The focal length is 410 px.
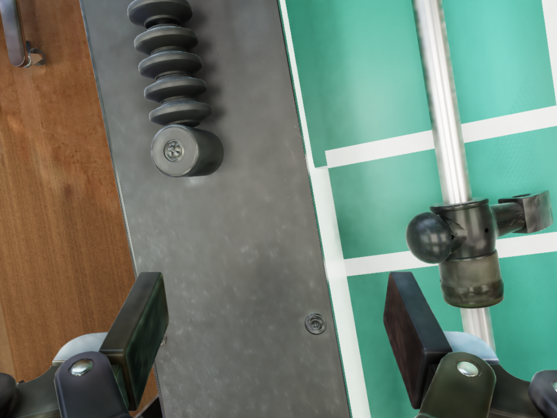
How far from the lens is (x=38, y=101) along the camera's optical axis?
126.0 centimetres

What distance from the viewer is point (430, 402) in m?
0.09

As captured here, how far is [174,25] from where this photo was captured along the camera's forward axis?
0.20 metres

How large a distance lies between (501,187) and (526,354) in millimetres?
128

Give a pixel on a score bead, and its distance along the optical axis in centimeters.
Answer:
(178, 115), 19.9 centimeters

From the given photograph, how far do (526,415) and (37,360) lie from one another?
1.58m

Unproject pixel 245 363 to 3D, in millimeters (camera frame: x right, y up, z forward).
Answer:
(-19, -89, 237)

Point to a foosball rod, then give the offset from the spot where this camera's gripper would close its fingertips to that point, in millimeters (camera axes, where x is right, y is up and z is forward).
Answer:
(471, 232), offset (106, 14, 76)

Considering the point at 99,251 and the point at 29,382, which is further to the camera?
the point at 99,251

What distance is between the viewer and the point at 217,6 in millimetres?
221

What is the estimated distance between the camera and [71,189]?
4.132ft

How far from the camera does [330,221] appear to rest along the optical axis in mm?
297

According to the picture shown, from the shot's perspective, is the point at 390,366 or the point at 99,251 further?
the point at 99,251

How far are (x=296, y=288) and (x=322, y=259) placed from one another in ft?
0.07

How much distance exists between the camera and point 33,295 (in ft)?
4.36

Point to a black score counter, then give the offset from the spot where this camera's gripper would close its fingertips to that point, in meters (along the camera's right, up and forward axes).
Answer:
(176,140), offset (-0.049, 0.059, 0.051)

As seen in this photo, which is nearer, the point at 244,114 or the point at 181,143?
the point at 181,143

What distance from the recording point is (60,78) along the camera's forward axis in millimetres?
1235

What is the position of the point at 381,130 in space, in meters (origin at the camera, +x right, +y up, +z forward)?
(0.080, 0.061, 0.319)

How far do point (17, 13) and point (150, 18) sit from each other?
1223mm
